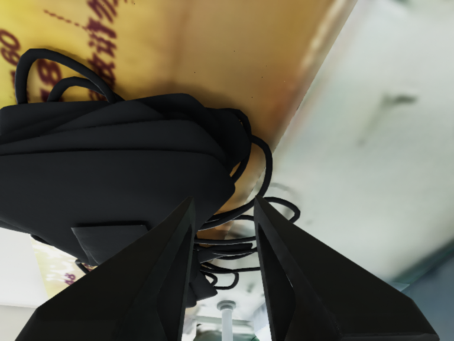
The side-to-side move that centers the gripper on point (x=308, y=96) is 0.06 m right.
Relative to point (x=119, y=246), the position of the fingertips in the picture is higher.
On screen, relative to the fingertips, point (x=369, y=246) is lower.
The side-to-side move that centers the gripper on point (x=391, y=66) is 0.11 m right.
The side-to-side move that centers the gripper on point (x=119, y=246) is 0.07 m left.
